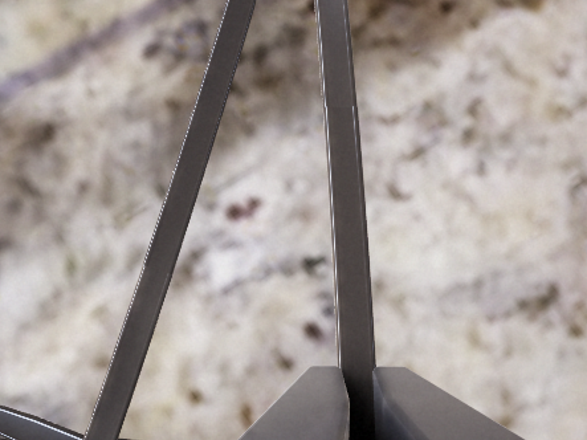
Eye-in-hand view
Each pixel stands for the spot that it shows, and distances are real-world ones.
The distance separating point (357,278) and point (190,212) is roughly 3.3 cm.
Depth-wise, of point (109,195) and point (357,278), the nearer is point (357,278).
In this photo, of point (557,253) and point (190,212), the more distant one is point (557,253).
